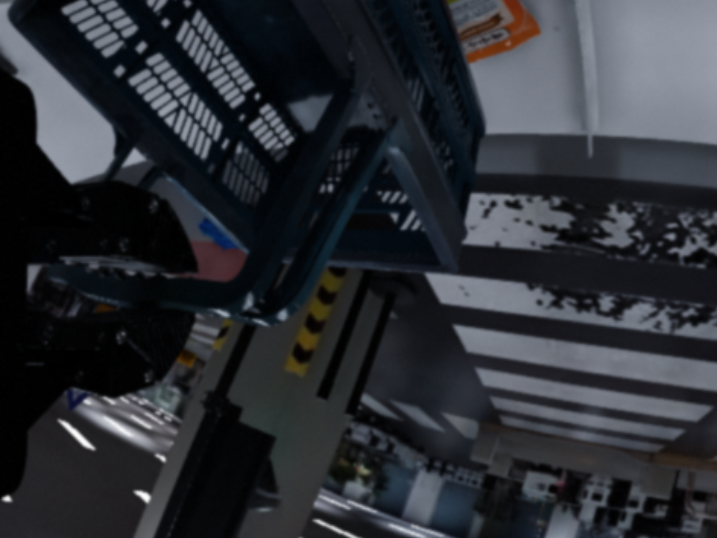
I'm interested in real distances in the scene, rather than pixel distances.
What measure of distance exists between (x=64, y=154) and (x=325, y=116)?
4.242 ft

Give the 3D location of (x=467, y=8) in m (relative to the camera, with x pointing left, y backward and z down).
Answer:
(-0.095, -0.320, -0.220)

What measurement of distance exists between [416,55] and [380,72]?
2.55 inches

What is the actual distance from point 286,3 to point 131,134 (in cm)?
16.3

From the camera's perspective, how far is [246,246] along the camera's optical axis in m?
0.386

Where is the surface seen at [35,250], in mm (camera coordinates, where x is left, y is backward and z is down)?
(76, -83, -5)

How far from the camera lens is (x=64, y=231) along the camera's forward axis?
0.095 meters

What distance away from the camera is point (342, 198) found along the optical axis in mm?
176

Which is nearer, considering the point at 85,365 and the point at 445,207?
the point at 85,365

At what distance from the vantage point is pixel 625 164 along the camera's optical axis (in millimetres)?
1316

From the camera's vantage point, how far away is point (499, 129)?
50.4 centimetres

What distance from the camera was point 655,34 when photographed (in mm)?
308

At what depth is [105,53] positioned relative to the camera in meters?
0.582

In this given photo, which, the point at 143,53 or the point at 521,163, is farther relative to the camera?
the point at 521,163

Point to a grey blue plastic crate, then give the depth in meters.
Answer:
[327, 75], 0.371 meters

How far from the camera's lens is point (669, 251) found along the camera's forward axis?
5.145 ft

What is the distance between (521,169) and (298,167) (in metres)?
1.577

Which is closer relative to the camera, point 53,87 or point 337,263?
point 337,263
